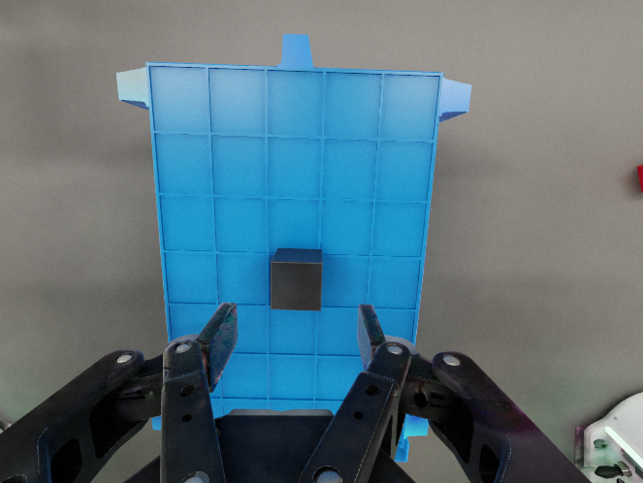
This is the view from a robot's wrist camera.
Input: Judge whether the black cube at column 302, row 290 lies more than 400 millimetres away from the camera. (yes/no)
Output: No.
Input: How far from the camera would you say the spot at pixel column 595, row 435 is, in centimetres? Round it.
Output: 45 centimetres.
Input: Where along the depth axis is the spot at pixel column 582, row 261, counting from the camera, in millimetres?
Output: 398 millimetres.
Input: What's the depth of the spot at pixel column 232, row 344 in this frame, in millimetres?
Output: 148 millimetres.
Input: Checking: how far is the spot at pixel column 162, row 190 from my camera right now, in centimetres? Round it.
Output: 22 centimetres.
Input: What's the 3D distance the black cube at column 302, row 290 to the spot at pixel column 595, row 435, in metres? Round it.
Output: 0.54 metres.
